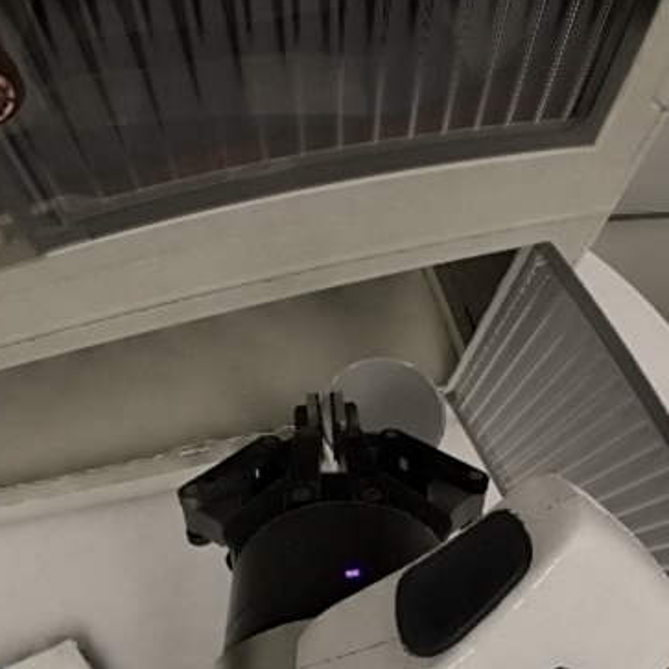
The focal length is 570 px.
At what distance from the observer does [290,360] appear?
1.581ft

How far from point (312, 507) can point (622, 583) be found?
0.10 metres

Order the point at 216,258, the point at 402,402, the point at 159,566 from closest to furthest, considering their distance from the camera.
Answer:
1. the point at 216,258
2. the point at 402,402
3. the point at 159,566

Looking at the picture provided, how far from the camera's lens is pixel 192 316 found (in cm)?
21.9

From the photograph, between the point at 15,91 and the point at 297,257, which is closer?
the point at 15,91

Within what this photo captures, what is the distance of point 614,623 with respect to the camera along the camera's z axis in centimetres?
9.3

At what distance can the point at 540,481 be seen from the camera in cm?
10.3

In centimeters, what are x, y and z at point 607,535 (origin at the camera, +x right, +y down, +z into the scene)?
(5.0, 3.6, 9.2)

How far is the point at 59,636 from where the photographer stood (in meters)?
0.38

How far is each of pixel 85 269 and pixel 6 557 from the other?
36.4cm

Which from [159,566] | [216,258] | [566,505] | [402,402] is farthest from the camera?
[159,566]

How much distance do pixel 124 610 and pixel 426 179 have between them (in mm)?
388

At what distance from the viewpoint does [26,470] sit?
430 millimetres

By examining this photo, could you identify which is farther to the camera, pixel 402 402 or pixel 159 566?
pixel 159 566

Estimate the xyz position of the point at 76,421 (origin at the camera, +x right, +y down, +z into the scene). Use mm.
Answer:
(-220, 73, 452)

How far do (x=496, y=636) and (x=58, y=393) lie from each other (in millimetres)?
463

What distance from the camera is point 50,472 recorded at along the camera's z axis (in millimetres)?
430

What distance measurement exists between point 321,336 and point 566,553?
0.41 metres

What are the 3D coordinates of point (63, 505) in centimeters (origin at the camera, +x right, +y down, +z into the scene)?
(-21.7, 13.7, 41.0)

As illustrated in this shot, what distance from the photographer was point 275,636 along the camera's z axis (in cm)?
11.6

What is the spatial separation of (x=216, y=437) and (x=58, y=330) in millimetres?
264

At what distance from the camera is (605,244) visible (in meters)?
0.89
